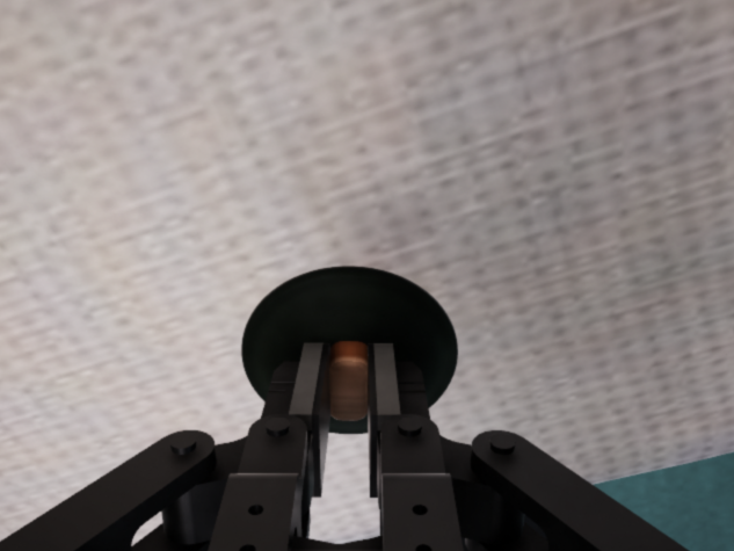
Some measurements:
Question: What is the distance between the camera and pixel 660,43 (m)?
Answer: I'd say 0.22 m.

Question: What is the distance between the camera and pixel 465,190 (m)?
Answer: I'd say 0.25 m.

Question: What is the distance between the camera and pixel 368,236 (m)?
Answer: I'd say 0.26 m.

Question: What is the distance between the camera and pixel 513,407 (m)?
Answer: I'd say 0.31 m.

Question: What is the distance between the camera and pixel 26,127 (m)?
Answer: I'd say 0.23 m.

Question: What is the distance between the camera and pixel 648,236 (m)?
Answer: I'd say 0.26 m.

